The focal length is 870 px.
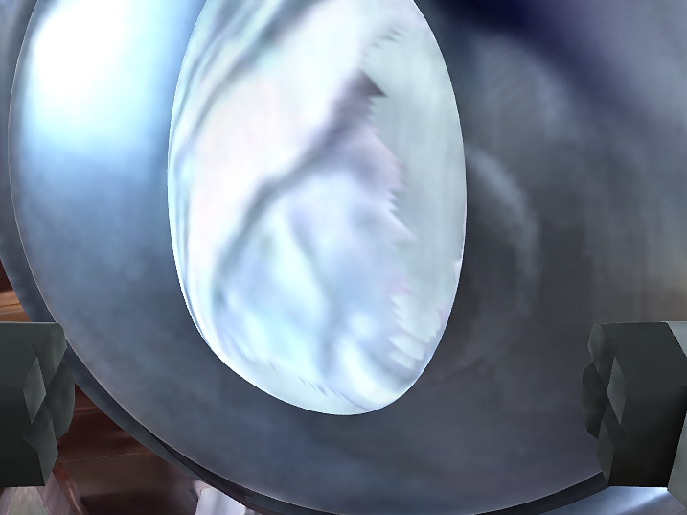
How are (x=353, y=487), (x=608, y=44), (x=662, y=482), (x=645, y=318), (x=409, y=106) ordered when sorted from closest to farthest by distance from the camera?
(x=662, y=482)
(x=409, y=106)
(x=608, y=44)
(x=645, y=318)
(x=353, y=487)

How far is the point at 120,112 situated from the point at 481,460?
0.156 m

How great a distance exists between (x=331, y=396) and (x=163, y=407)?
0.326ft

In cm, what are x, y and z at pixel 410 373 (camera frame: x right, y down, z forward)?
(1.6, 2.7, 20.6)

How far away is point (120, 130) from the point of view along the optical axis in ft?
0.802

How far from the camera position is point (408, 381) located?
20.8cm

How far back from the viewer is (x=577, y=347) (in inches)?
10.09

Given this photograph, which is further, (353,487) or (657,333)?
(353,487)

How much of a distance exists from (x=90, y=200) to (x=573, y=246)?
139 millimetres

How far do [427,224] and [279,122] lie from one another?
0.041 metres

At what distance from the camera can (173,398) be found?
0.943 ft

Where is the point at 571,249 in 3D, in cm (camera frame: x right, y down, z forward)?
(6.3, -0.2, 24.0)

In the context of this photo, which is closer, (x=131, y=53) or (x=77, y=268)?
(x=131, y=53)

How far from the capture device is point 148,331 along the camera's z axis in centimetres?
27.2

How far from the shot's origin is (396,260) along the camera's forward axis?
0.196 m

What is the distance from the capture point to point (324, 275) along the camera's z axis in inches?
7.87

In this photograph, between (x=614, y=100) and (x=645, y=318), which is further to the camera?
(x=645, y=318)

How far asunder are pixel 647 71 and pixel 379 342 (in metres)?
0.100

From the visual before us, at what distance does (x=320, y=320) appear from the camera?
20.3 centimetres

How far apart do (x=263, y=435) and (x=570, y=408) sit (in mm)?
99

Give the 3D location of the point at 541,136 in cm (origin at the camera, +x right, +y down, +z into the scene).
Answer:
(5.2, -3.1, 22.7)

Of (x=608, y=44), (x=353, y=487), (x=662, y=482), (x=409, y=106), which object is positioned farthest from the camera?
(x=353, y=487)

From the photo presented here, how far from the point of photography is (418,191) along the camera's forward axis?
0.196 m
